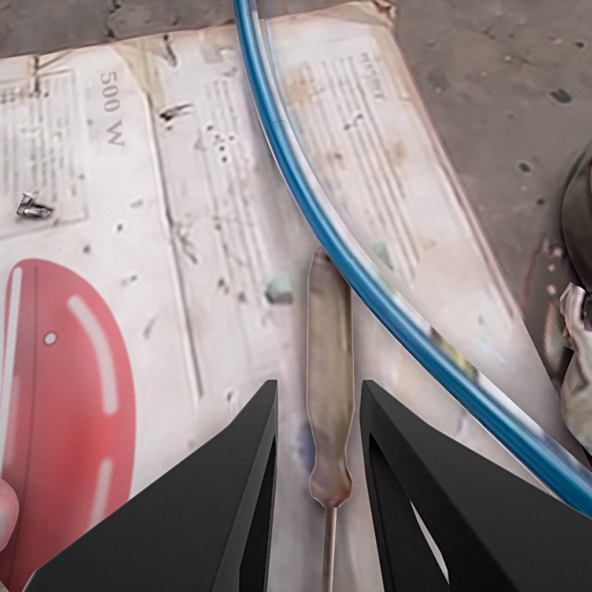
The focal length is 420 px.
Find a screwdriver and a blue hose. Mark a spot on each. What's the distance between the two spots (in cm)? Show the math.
Screwdriver: pixel (329, 370), depth ≈ 12.7 cm
Blue hose: pixel (544, 455), depth ≈ 10.2 cm
Gap across the image ≈ 5.3 cm
Depth gap = 12.7 - 10.2 = 2.5 cm
Total distance = sqrt(gap across the image^2 + depth gap^2) = sqrt(5.3^2 + 2.5^2) = 5.9 cm
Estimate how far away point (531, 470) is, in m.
0.104
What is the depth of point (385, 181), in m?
0.166
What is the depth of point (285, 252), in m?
0.156
